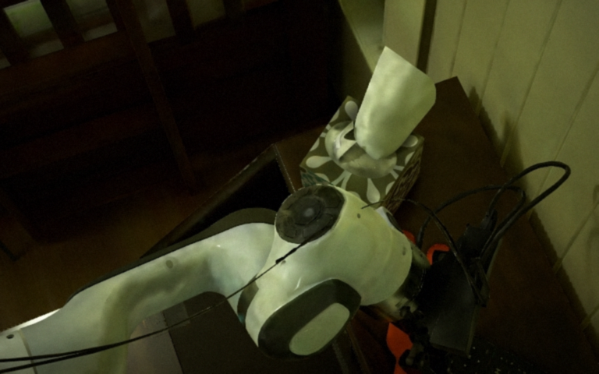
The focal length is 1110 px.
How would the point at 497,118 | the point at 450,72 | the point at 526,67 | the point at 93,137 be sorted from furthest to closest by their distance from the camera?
the point at 93,137 > the point at 450,72 > the point at 497,118 > the point at 526,67

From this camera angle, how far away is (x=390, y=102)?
1.310m

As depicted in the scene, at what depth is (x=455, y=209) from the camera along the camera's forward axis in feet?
4.767

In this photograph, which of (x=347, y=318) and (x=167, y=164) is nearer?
(x=347, y=318)

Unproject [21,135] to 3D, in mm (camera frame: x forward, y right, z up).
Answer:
(2314, -580, 106)

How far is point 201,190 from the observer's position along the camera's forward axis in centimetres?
261.2

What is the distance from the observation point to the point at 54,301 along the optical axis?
99.75 inches

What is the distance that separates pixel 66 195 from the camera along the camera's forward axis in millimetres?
2470

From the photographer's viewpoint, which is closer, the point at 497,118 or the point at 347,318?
the point at 347,318

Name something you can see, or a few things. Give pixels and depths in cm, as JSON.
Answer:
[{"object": "standing tissue", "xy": [389, 99], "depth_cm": 131.0}]

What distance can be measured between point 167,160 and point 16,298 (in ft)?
1.554

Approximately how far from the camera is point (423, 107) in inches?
52.43

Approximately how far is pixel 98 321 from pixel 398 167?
453 mm

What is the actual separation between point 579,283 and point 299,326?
1.606 feet

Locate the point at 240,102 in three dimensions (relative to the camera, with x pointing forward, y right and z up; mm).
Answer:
(2467, -131, 188)

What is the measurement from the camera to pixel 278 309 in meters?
1.072

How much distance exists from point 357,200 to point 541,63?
0.315 meters

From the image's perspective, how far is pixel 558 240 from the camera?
142.9cm
